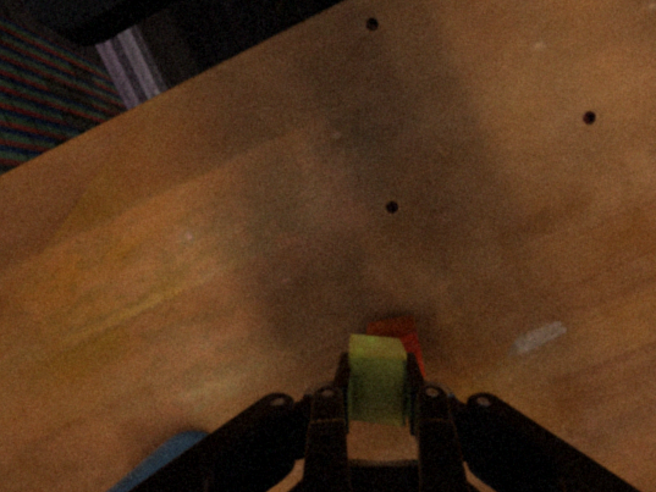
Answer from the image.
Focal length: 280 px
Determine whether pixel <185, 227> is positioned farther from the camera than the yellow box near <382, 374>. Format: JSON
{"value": true}

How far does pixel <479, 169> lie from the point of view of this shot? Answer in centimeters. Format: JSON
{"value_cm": 19.7}

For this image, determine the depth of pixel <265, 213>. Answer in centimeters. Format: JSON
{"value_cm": 23.2}

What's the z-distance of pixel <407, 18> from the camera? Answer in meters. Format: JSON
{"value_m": 0.200}

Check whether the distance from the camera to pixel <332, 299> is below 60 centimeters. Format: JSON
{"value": true}

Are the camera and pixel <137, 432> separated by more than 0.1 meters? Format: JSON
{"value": true}

